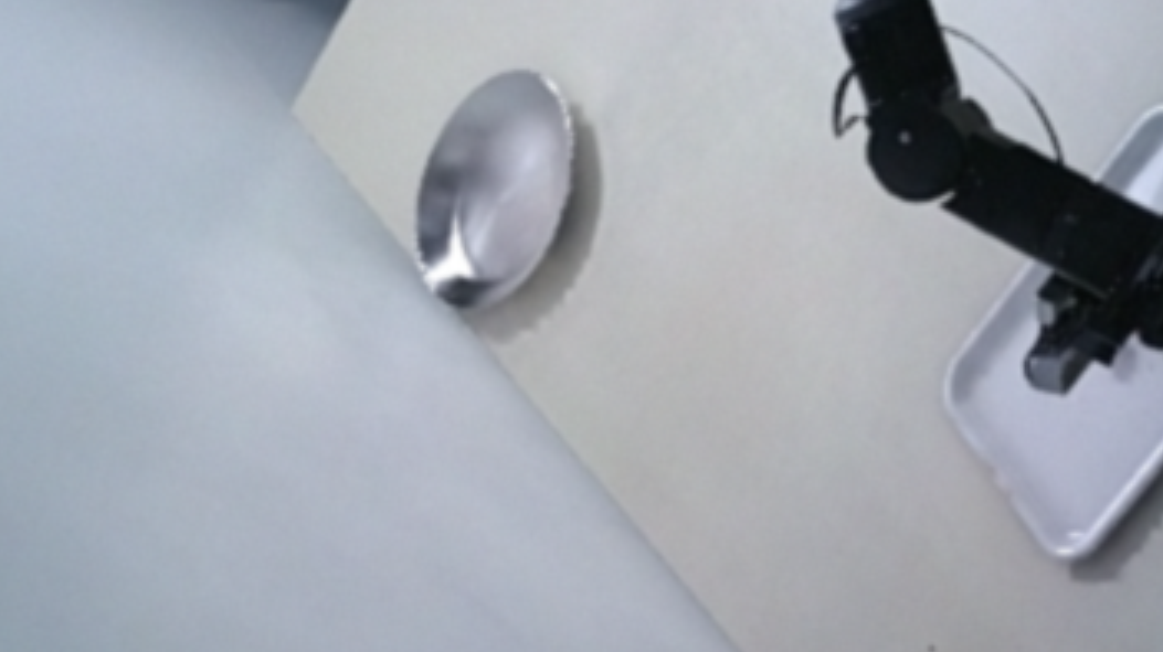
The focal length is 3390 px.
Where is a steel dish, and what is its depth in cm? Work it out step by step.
Pixel: (488, 150)
Edge pixels: (455, 307), (533, 73)
Size in the image = √((533 - 455)² + (307 - 73)²) = 247 px
Physical size ≈ 19.4 cm
Distance from the camera = focal length · physical size / size in the image = 3390 · 19.4 / 247 = 266.3 cm
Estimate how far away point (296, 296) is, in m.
2.539
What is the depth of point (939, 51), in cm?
195.5
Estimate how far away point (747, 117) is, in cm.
249.5
